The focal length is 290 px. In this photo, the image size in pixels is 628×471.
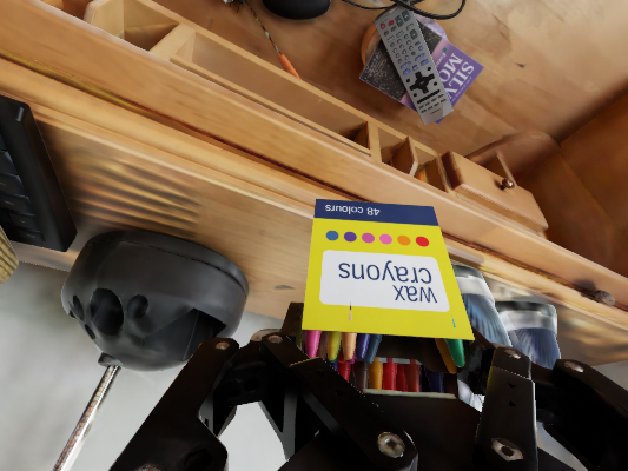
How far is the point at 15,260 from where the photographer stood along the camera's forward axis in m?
0.243

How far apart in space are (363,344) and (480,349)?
1.87 inches

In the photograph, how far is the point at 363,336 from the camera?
4.80 inches

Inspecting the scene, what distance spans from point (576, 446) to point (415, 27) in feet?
1.585

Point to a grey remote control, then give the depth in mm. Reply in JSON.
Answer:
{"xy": [428, 83], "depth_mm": 457}

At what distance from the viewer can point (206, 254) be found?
27.2 centimetres

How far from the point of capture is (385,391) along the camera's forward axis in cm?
8.9

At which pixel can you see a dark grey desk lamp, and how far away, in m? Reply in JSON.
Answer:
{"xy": [118, 282], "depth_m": 0.236}

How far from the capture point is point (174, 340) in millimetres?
274

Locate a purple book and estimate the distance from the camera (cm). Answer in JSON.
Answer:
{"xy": [450, 60], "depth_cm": 44.3}

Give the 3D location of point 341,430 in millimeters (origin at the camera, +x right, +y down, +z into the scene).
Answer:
(7, 46, 68)

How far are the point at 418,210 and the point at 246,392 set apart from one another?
128 mm

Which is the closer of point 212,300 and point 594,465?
point 594,465

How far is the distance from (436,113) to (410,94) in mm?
58

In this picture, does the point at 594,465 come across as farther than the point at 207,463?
Yes

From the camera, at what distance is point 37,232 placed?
0.751ft

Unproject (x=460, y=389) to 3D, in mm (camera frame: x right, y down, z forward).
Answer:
(147, 154, 287)

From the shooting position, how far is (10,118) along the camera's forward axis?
16.0 centimetres

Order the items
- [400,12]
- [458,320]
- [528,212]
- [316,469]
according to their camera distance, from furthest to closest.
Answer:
1. [528,212]
2. [400,12]
3. [458,320]
4. [316,469]

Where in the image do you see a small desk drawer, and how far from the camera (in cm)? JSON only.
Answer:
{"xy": [528, 216], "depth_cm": 47.7}

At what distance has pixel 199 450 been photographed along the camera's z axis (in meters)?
0.064
